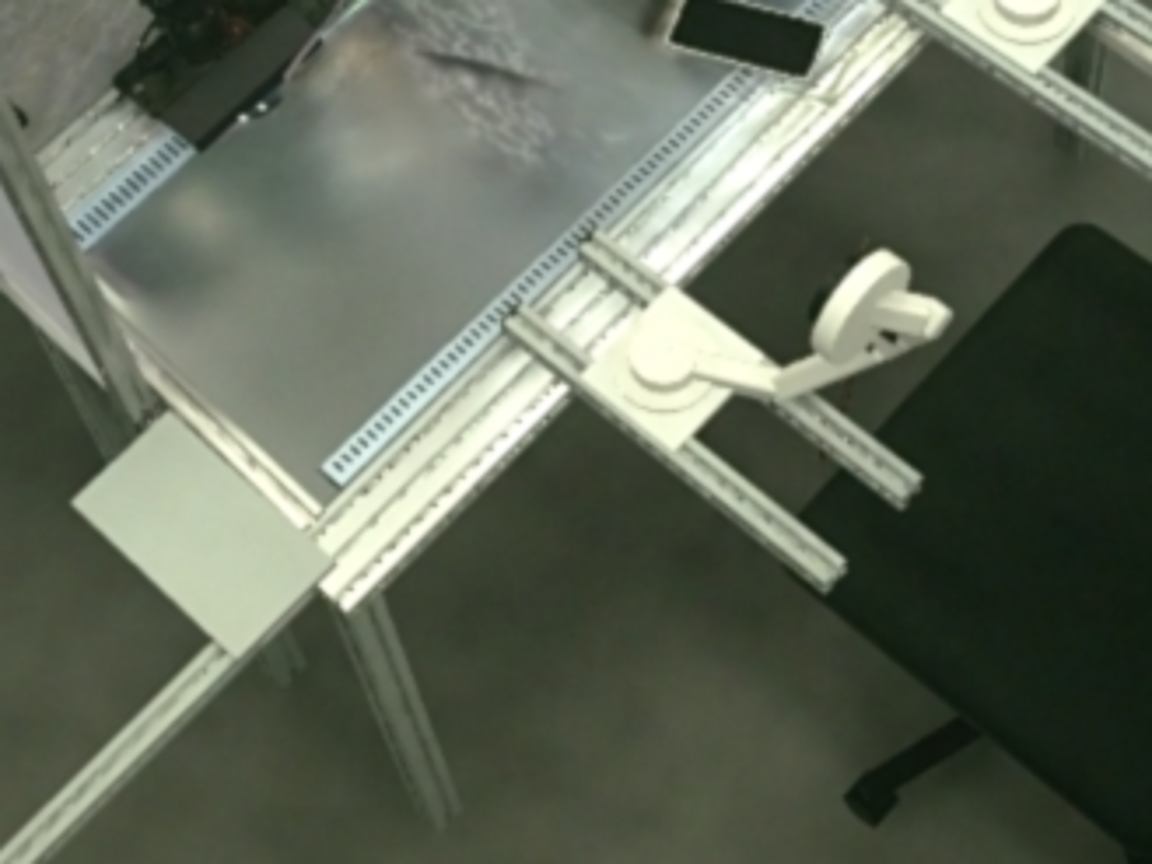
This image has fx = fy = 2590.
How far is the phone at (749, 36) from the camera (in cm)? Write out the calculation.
True size ≈ 15.6 cm
Endpoints: (675, 17), (821, 55)
Size in the image = √((821 − 675)² + (55 − 17)²) = 151 px
Depth = focal length × true size ÷ size in the image = 2590 × 15.6 ÷ 151 = 267.6 cm
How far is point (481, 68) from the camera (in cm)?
269.2
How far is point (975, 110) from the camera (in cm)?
347.5
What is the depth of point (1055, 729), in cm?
247.3
